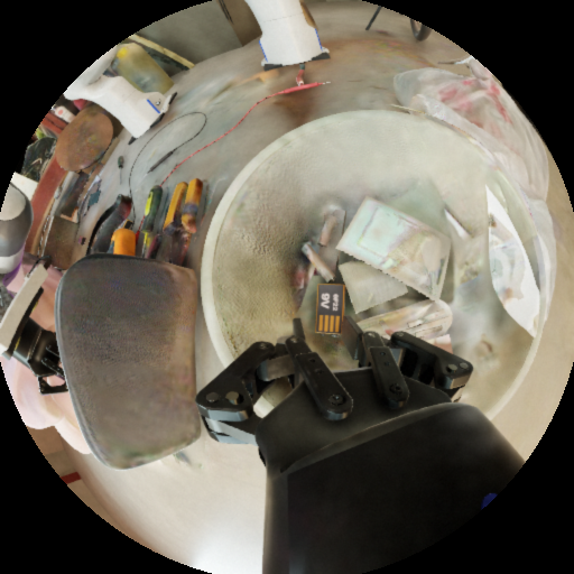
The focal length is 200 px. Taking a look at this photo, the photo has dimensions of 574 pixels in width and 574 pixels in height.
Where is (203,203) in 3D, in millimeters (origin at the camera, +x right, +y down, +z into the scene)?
(-124, -124, 269)

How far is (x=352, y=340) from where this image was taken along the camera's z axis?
0.451 feet

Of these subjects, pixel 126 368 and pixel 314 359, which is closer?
pixel 314 359

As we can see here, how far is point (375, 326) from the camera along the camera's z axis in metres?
0.17

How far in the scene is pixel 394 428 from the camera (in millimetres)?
30

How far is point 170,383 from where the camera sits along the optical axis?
184 mm

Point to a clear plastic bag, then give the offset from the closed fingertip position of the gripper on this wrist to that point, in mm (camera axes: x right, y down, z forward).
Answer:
(433, 108), offset (126, -223, -52)

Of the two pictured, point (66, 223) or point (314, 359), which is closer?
point (314, 359)

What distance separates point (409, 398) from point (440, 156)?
0.616 ft

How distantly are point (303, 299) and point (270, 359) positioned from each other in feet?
0.34

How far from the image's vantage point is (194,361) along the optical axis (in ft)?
0.76

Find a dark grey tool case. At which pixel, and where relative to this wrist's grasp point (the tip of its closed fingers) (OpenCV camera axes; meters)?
(131,413), offset (-0.184, 0.092, -0.033)

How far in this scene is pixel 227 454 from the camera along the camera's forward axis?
0.679 feet

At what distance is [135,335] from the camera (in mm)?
158

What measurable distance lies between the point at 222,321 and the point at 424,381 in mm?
134

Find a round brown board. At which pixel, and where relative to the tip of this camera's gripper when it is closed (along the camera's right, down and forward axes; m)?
[96, 156], offset (-0.815, -0.574, 0.284)

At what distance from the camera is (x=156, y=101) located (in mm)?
373

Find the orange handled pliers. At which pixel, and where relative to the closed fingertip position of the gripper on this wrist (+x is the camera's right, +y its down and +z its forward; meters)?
(184, 210), offset (-0.172, -0.140, 0.080)

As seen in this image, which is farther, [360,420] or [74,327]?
[74,327]

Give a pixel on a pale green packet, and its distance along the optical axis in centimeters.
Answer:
[375,244], 16.3 centimeters

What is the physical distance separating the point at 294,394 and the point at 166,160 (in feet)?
1.58

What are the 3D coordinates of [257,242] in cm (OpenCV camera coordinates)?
(-2.5, -3.7, 16.7)
